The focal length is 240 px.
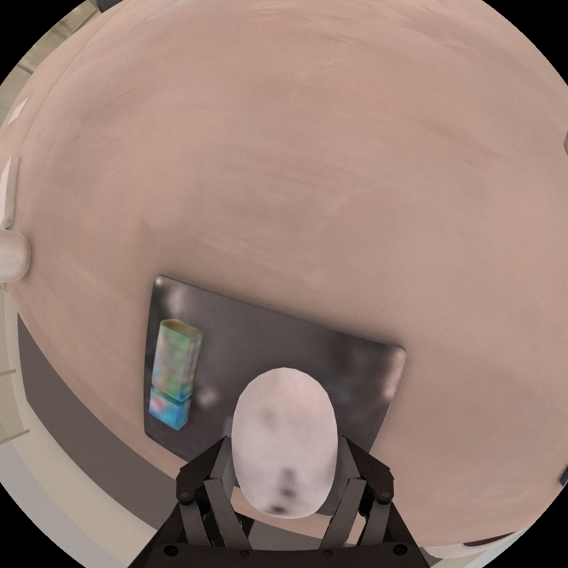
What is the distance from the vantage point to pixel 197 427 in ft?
0.514

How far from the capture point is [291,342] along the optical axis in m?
0.144

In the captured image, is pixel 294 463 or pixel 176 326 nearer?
pixel 294 463

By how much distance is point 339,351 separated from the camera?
0.138m

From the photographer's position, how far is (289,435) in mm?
97

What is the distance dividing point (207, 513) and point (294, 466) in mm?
54

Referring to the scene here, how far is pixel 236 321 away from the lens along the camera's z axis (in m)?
0.150

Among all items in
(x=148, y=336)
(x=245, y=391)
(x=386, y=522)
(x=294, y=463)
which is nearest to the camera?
(x=386, y=522)

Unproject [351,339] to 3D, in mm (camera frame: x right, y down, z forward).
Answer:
(41, 34, 137)

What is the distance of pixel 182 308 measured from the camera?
0.157 m

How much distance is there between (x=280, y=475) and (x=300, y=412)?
0.132 ft

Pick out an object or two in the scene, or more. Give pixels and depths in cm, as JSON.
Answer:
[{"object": "white computer mouse", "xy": [273, 464], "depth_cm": 9.7}]

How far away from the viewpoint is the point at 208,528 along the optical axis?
25.2 centimetres

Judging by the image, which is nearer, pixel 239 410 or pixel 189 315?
pixel 239 410

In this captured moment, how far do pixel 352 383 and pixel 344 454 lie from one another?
46 millimetres

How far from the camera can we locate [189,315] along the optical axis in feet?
0.513

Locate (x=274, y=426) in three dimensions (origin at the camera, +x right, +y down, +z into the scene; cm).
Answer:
(-0.4, 6.7, 9.9)
